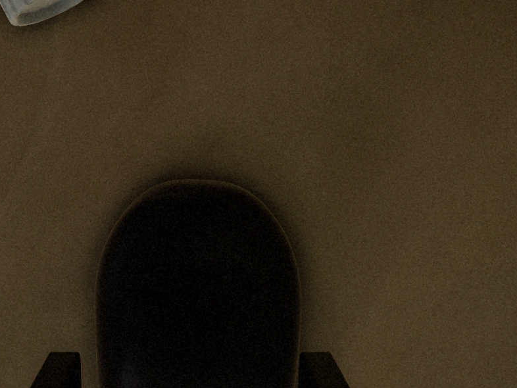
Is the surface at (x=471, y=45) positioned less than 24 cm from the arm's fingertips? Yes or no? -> yes
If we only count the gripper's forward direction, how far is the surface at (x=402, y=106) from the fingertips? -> 5.3 cm
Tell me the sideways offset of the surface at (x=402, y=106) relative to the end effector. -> 6.7 cm right
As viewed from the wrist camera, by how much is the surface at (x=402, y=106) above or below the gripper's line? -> 6.8 cm up
